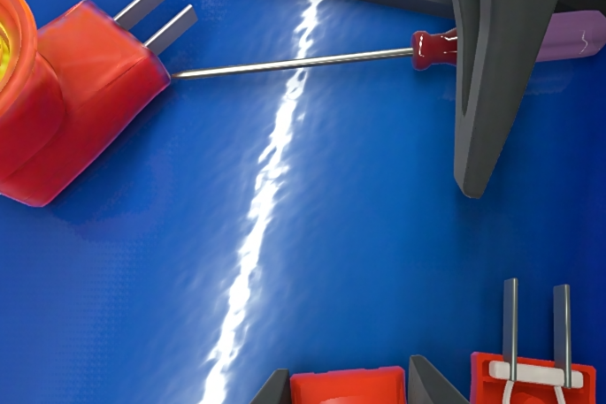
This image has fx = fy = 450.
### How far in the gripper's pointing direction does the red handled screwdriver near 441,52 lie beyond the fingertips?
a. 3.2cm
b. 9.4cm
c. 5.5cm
c

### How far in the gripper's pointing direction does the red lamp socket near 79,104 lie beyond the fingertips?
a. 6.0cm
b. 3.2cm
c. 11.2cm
b

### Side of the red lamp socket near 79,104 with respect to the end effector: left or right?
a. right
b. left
b

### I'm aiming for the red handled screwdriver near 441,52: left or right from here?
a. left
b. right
b

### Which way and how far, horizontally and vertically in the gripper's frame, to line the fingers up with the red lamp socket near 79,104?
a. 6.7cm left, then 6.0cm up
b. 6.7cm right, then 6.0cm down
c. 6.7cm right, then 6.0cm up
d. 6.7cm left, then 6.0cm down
a

